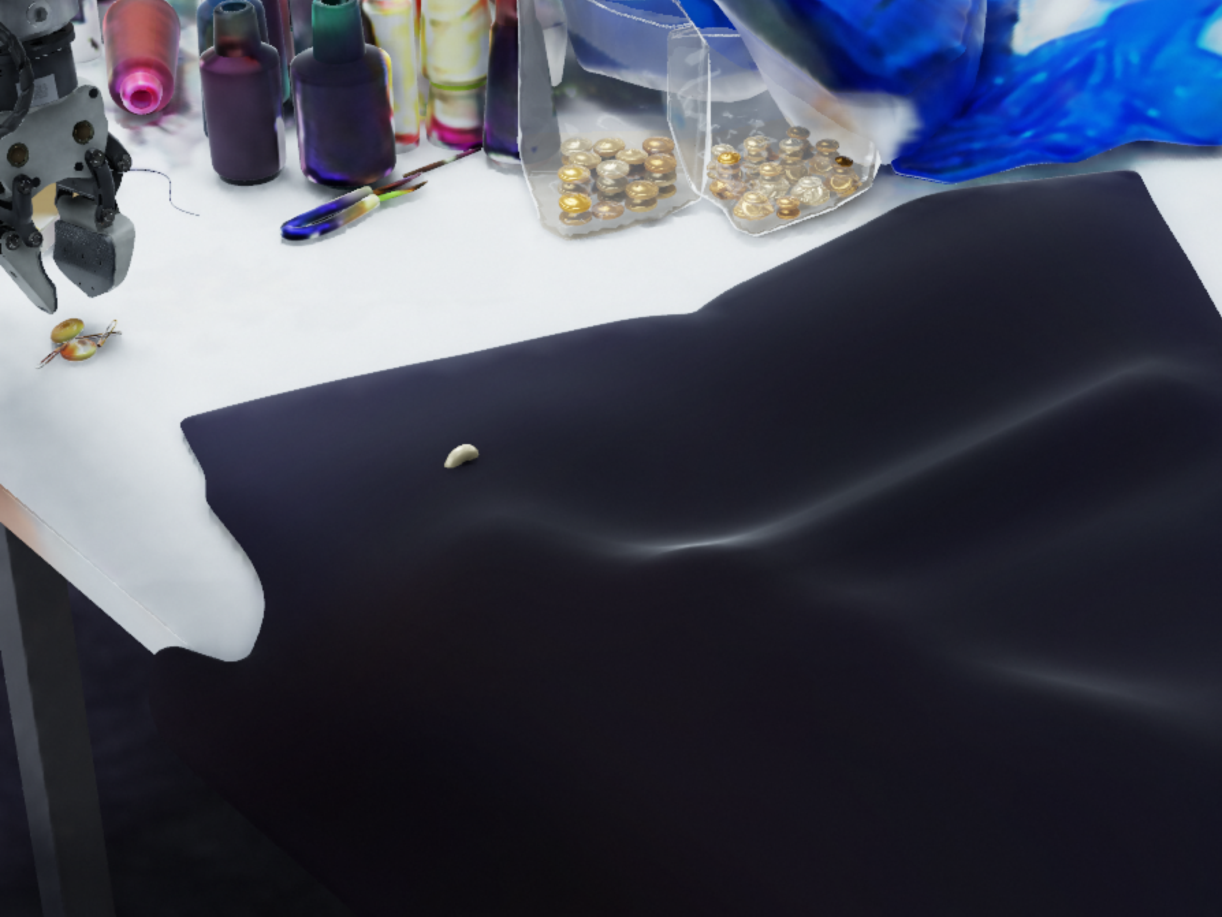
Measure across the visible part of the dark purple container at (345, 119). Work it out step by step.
Physical span ≈ 5.9 cm
Edge pixels: (292, 93), (392, 88)
Span in the image = sqrt((392 - 292)^2 + (93 - 88)^2) = 100 px
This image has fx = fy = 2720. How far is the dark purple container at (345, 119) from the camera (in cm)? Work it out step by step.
Distance = focal length * physical span / span in the image = 2720 * 5.9 / 100 = 160.5 cm
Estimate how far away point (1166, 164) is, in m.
1.66
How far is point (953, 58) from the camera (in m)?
1.61
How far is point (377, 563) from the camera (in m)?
1.25
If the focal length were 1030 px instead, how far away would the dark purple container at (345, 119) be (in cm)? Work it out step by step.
Distance = focal length * physical span / span in the image = 1030 * 5.9 / 100 = 60.8 cm
